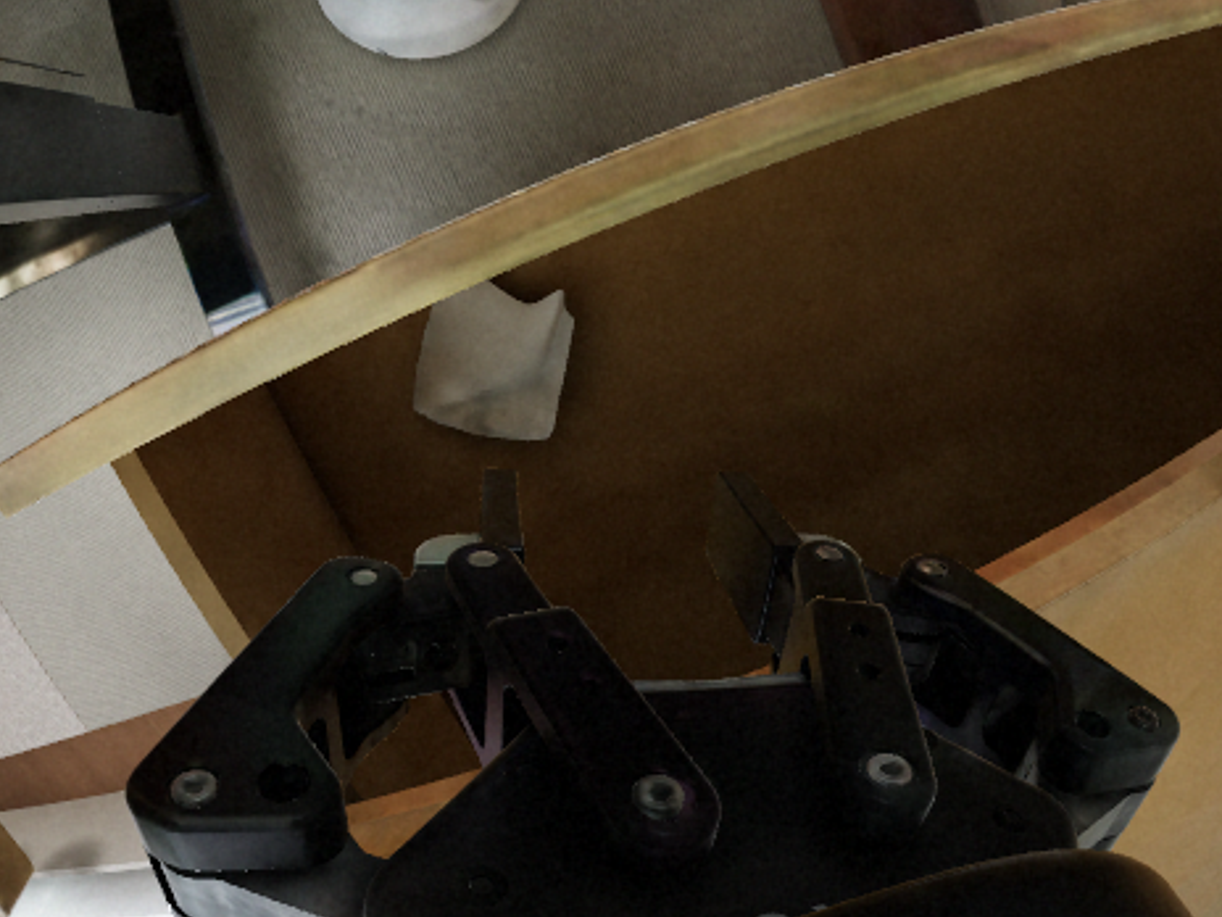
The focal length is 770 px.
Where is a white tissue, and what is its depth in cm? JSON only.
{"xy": [512, 367], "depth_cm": 36.1}
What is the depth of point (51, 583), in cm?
104.9
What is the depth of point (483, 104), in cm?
83.4
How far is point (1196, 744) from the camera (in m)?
0.204
